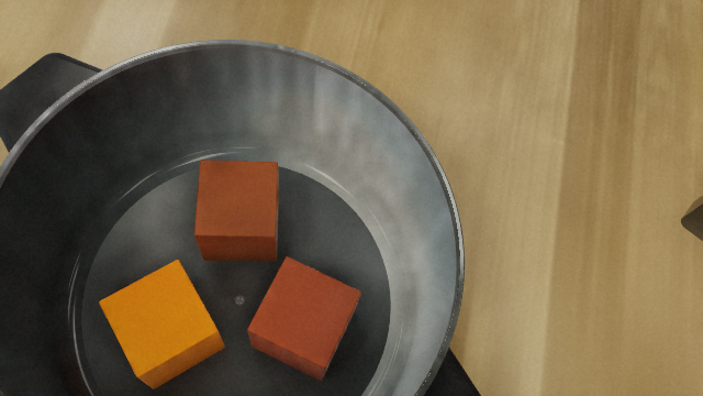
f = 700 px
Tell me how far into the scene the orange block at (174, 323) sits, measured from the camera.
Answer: 0.200 metres
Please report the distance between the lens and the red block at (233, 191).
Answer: 0.217 metres
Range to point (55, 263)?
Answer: 0.220 metres
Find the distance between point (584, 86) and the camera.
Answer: 0.278 metres
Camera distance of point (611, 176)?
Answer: 0.264 metres
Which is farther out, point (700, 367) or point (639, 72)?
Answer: point (639, 72)
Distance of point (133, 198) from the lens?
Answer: 0.240 metres
